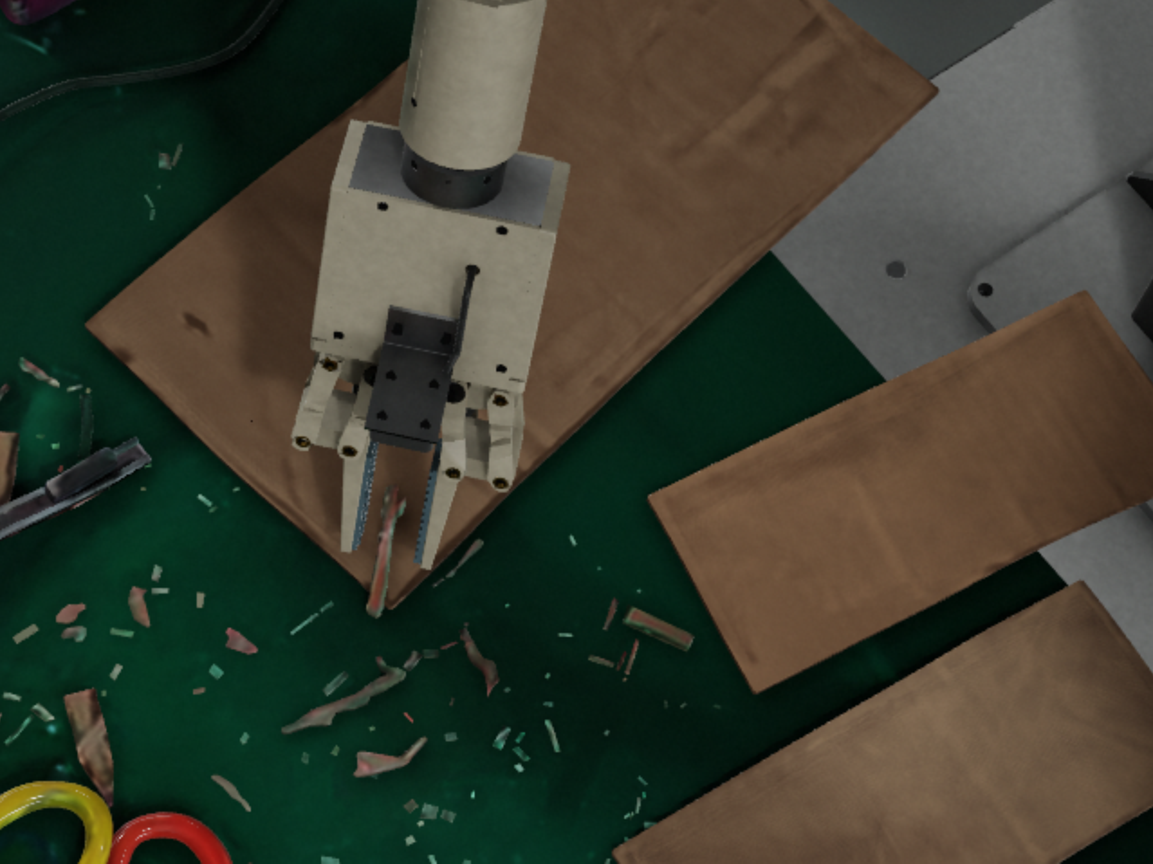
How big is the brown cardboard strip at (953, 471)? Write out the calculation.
Actual size ~ 21.9 cm
Opposite edges: (698, 596), (1148, 377)
Size in the image = sqrt((1148 - 698)**2 + (596 - 377)**2) = 500 px
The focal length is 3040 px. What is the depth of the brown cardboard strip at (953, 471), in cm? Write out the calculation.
Distance from the camera = focal length * actual size / size in the image = 3040 * 21.9 / 500 = 133.2 cm
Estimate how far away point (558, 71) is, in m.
1.336
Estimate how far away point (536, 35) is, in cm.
102.5
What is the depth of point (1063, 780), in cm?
119.7
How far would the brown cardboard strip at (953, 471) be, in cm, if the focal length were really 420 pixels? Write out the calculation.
Distance from the camera = focal length * actual size / size in the image = 420 * 21.9 / 500 = 18.4 cm
